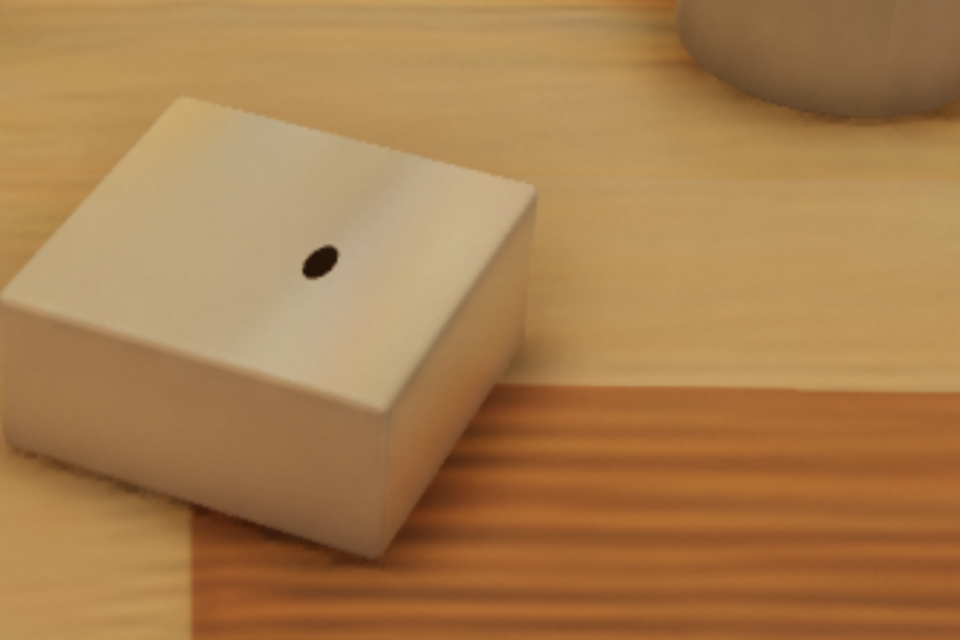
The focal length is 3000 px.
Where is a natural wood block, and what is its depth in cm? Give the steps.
Location: (315, 410)
Endpoints: (46, 244), (492, 385)
Apparent size = sqrt((492 - 46)^2 + (385 - 244)^2) = 468 px
True size: about 3.4 cm
Depth = focal length * true size / apparent size = 3000 * 3.4 / 468 = 21.8 cm
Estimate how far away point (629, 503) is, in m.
0.21
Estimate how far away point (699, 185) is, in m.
0.25
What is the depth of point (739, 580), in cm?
20.4
